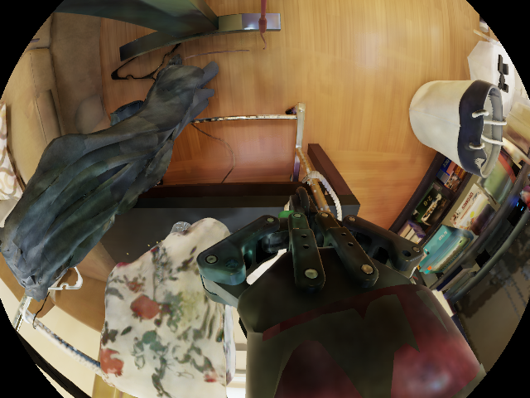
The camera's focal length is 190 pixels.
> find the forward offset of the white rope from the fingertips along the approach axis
about 23.5 cm
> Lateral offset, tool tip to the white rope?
right 7.7 cm
